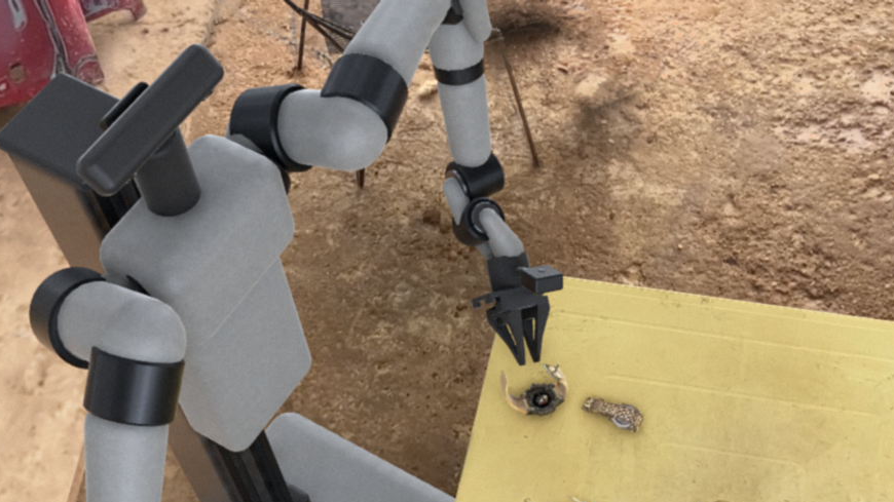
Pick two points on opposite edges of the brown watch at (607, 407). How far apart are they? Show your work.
True span: about 8.1 cm
Edges: (587, 398), (641, 423)
Apparent span = sqrt((641 - 587)^2 + (423 - 398)^2) = 60 px
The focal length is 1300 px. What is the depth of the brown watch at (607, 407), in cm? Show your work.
Distance = focal length * true span / apparent span = 1300 * 8.1 / 60 = 175.5 cm
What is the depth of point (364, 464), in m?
2.288
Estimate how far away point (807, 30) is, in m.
2.997
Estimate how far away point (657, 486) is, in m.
1.670
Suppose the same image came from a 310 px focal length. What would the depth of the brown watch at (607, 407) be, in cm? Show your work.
Distance = focal length * true span / apparent span = 310 * 8.1 / 60 = 41.9 cm
